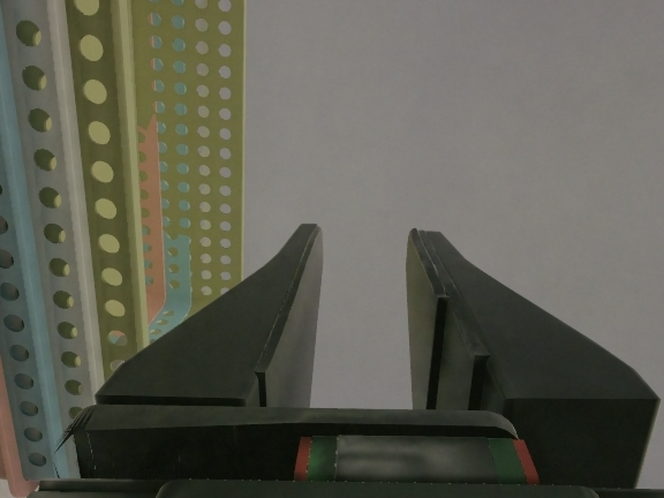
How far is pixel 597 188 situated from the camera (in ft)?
1.92

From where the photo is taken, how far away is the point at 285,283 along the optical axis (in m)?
0.11

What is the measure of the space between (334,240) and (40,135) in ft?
1.45

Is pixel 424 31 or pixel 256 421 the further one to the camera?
pixel 424 31

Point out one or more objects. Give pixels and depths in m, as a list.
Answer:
- green container (96, 34): 0.182 m
- white container (76, 218): 0.202 m
- blue container (29, 301): 0.214 m

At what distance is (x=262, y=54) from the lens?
1.865 ft

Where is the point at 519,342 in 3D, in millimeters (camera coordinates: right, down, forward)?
(31, 16, 83)

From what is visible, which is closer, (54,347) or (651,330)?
(54,347)

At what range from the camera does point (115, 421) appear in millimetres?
67

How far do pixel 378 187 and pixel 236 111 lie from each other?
0.830 ft

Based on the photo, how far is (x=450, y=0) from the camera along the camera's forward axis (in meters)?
0.54

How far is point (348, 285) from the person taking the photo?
2.085 ft

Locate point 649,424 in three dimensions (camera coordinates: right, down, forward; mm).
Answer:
(46, 25, 70)

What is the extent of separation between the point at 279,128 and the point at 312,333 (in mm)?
490

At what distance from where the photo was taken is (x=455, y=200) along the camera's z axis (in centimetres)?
60.0

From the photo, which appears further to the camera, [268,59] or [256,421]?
[268,59]

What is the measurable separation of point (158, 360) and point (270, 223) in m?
0.54

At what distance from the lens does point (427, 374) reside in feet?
0.36
